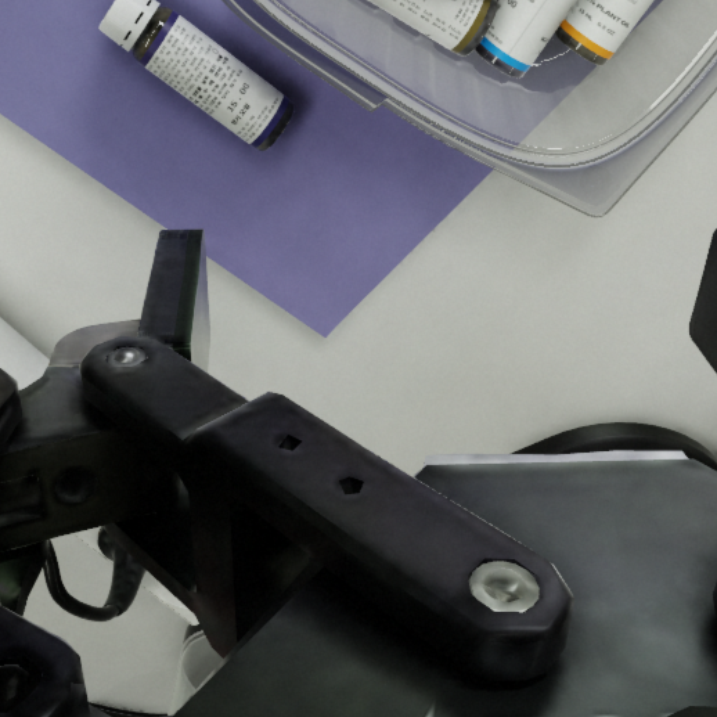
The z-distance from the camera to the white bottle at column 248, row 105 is 36 cm.
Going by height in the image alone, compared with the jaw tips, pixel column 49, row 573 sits lower.
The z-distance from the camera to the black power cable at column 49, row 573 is 39 cm.
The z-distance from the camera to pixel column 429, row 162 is 40 cm.
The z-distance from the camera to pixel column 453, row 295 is 44 cm.
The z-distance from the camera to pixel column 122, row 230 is 43 cm.
